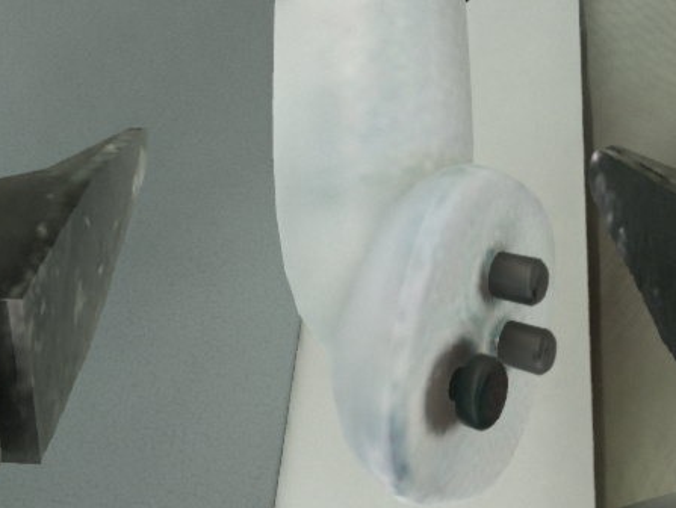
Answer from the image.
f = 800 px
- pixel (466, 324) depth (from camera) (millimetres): 141
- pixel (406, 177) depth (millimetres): 138
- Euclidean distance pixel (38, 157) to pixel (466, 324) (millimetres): 355
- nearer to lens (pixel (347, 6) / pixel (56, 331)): pixel (56, 331)
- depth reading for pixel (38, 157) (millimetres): 434
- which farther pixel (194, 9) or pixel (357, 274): pixel (194, 9)
